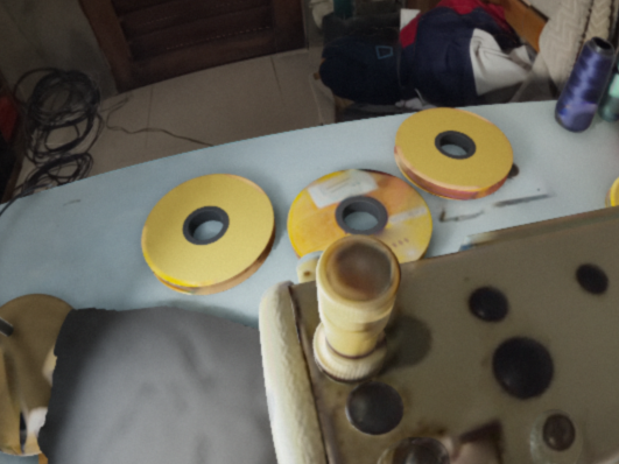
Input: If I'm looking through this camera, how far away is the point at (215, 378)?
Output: ~11.2 inches
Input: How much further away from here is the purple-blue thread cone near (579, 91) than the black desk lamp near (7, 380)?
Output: ~4.3 inches
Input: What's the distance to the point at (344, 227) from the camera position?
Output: ~14.1 inches
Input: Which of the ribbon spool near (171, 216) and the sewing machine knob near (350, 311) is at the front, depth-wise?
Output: the sewing machine knob
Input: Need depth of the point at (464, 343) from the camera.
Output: ~3.8 inches
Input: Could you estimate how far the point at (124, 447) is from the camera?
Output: ~10.0 inches
